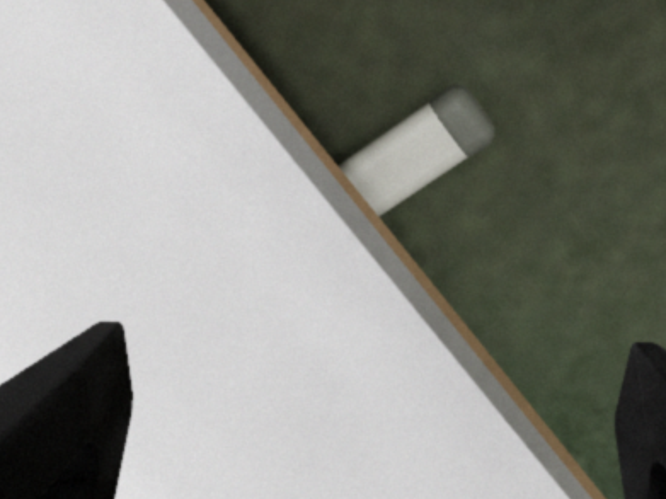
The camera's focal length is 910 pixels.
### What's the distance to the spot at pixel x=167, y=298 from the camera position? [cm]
23.6 cm

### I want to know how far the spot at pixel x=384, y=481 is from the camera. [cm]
25.9 cm

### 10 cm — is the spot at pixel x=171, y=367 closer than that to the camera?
No

